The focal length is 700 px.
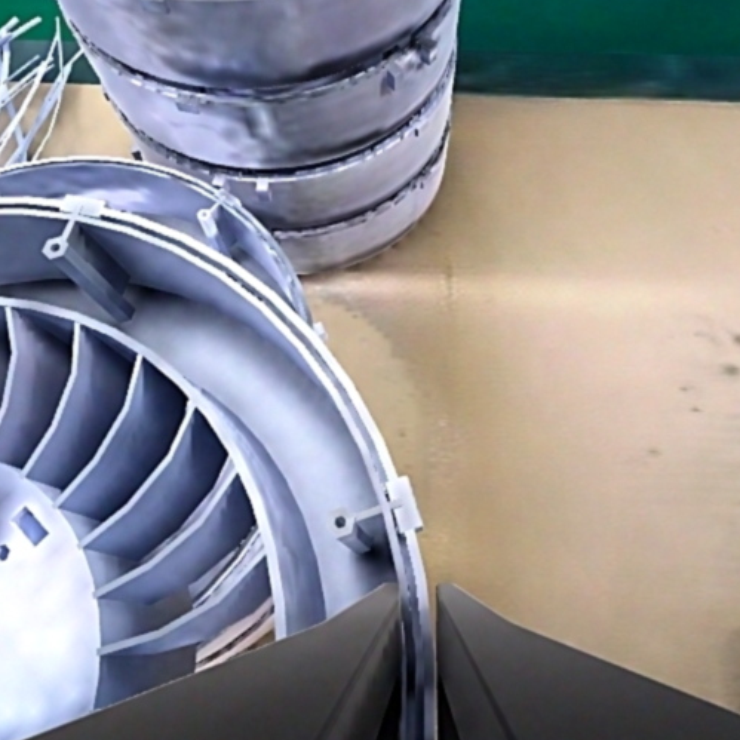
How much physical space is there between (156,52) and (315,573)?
0.175m

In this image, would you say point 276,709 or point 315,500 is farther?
point 315,500

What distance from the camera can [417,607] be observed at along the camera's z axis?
106 mm

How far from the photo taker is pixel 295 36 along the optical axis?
210mm

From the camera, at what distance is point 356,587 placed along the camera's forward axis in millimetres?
131

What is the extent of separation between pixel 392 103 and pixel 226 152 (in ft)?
0.217

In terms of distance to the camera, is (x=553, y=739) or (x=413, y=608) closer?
(x=553, y=739)

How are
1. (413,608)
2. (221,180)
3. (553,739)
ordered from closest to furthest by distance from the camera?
(553,739)
(413,608)
(221,180)

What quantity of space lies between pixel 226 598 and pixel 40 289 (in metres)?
0.087

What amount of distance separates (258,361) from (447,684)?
7.9cm

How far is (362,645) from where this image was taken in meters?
0.069

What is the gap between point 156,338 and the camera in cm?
15.0

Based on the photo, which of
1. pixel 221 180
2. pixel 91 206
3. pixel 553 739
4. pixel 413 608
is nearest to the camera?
pixel 553 739

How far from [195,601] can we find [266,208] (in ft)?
0.559

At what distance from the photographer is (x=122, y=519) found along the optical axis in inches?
4.40

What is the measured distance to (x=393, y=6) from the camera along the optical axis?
0.713ft

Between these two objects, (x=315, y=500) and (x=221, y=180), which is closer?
(x=315, y=500)

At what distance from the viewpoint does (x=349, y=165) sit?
280 mm

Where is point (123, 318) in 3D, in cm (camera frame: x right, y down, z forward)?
(-5.1, -1.1, 15.1)

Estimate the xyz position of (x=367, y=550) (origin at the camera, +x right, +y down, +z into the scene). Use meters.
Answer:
(0.000, 0.032, 0.132)

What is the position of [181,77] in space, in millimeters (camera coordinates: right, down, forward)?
(-63, -98, 230)

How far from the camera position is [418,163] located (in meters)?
0.314

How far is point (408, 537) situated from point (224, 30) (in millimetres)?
169
